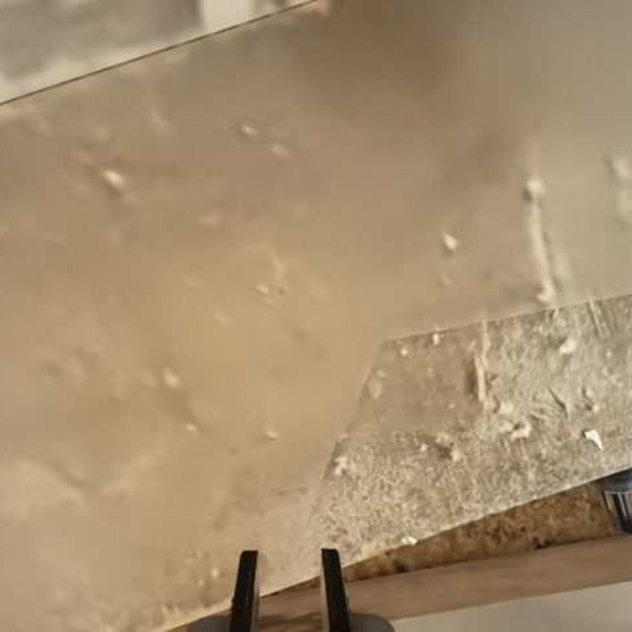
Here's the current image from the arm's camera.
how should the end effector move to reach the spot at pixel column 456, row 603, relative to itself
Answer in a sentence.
The move is 13.8 cm right, 16.7 cm down and 18.5 cm forward.

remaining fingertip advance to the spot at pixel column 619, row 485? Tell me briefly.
Close to 18.0 cm.

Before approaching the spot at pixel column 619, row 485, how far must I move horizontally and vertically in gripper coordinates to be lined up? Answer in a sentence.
To line the gripper up with the spot at pixel column 619, row 485 in its own frame, it should move 26.1 cm right and 6.1 cm down.

